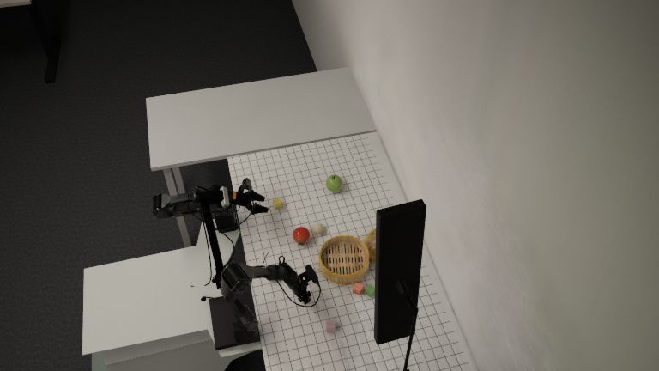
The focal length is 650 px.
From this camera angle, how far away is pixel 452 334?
8.557 feet

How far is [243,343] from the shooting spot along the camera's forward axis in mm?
2569

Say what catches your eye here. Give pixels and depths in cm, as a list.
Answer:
- steamer basket [332, 276]: 275.6 cm

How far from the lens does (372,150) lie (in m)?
3.33

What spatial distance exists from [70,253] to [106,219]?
1.000 feet

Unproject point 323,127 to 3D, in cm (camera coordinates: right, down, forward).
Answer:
(-3.0, -31.1, 346.9)

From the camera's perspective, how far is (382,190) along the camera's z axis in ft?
10.32

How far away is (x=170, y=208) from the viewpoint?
9.240 ft

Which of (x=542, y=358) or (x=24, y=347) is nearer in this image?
(x=542, y=358)

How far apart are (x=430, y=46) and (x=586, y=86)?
1020 mm

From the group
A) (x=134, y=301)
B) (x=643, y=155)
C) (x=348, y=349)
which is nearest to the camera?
(x=643, y=155)

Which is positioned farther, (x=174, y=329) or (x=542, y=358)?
(x=174, y=329)

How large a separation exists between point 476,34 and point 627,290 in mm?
906

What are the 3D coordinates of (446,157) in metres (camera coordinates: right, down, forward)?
(0.442, -0.105, 2.436)

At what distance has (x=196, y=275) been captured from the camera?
283.9 cm

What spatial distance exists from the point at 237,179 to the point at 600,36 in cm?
212.8

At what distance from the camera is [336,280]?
2.76 meters

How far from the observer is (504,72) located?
71.95 inches
